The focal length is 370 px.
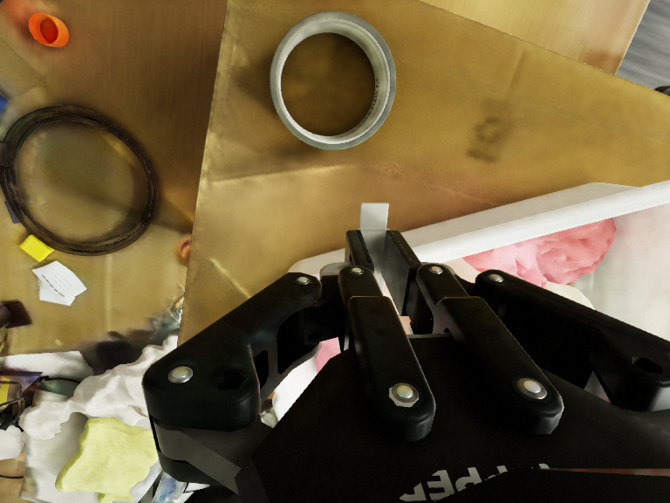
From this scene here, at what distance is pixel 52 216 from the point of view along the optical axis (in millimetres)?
572

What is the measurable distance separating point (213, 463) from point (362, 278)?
2.54 inches

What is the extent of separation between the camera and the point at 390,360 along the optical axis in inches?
3.08

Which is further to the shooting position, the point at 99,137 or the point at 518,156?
the point at 99,137

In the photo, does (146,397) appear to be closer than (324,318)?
Yes

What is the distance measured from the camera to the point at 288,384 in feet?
0.945

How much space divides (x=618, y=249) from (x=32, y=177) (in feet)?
2.457

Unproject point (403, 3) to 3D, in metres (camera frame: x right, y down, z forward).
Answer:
(0.052, -0.188, 0.283)

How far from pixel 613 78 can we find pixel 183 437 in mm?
410

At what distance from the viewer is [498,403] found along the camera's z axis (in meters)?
0.073

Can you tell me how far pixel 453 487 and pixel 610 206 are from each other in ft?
0.876

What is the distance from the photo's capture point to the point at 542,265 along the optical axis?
34.9 centimetres

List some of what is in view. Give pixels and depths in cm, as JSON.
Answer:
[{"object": "yellow cloth", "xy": [121, 448], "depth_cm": 68.2}, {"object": "grey tape roll", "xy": [340, 18], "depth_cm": 24.4}, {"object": "dark cable coil", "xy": [17, 217], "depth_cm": 56.6}, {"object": "small yellow rectangle", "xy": [37, 246], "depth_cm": 57.6}, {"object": "white cloth", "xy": [127, 387], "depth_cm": 63.0}]

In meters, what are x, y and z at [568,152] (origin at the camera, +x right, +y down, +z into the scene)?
(0.215, -0.091, 0.343)

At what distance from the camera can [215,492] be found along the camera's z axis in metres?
0.705

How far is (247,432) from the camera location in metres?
0.076

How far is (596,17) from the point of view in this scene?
54.0 centimetres

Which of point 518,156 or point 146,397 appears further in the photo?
point 518,156
